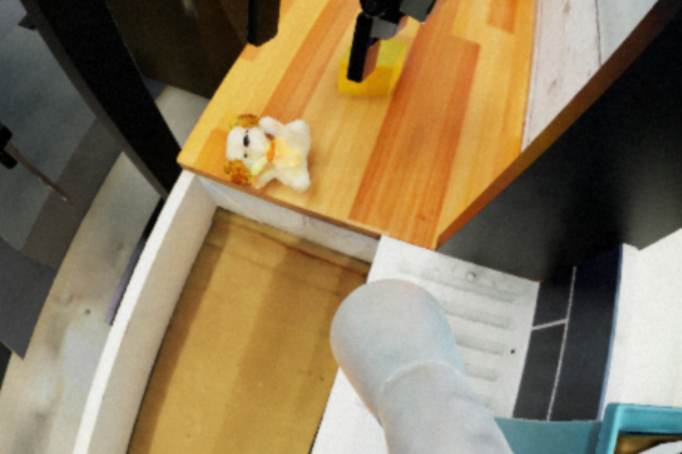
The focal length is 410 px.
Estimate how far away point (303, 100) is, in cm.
30.9
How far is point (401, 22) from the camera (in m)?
0.181
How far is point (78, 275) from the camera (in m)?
0.692
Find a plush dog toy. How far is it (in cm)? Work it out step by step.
Position in the image: (253, 160)
Endpoints: (264, 185), (273, 120)
Size in the image = sqrt((273 - 264)**2 + (185 - 120)**2) = 66 px
Real size ~ 4.3 cm
Depth = focal length * real size / size in the image = 410 * 4.3 / 66 = 26.7 cm
